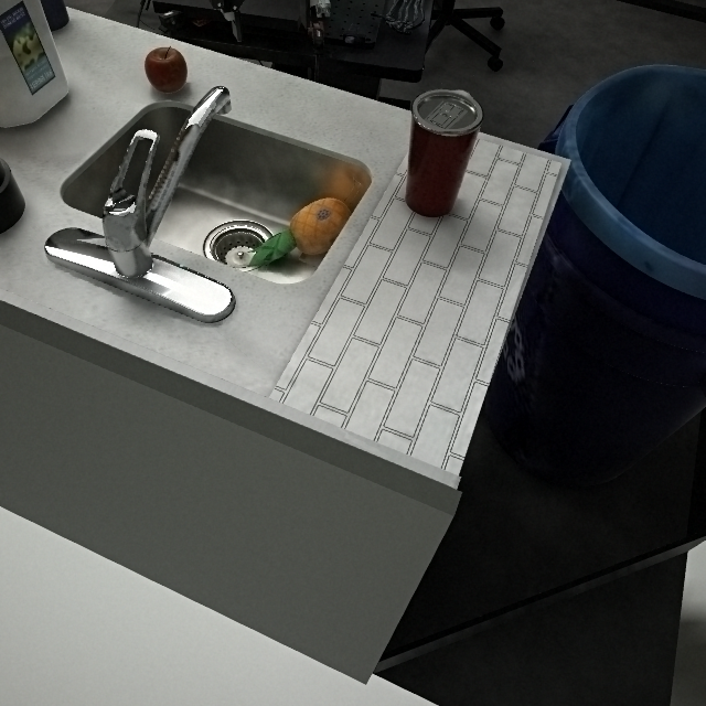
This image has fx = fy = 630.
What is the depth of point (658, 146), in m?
1.277
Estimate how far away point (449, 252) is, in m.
0.828
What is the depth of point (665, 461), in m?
1.662
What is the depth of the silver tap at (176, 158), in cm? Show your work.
True size ~ 24.8 cm
Edges: (118, 273), (212, 88)
Size in the image = sqrt((212 - 118)**2 + (273 - 88)**2) = 208 px
Depth = focal length * true size / size in the image = 630 * 24.8 / 208 = 75.1 cm
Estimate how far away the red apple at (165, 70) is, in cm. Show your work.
True size ~ 6.2 cm
Edges: (145, 72), (187, 68)
Size in the image = sqrt((187 - 145)**2 + (72 - 68)**2) = 42 px
Depth = focal length * true size / size in the image = 630 * 6.2 / 42 = 93.0 cm
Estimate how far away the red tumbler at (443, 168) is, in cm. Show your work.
True size ~ 7.5 cm
Edges: (407, 163), (465, 171)
Size in the image = sqrt((465 - 407)**2 + (171 - 163)**2) = 59 px
Depth = focal length * true size / size in the image = 630 * 7.5 / 59 = 80.1 cm
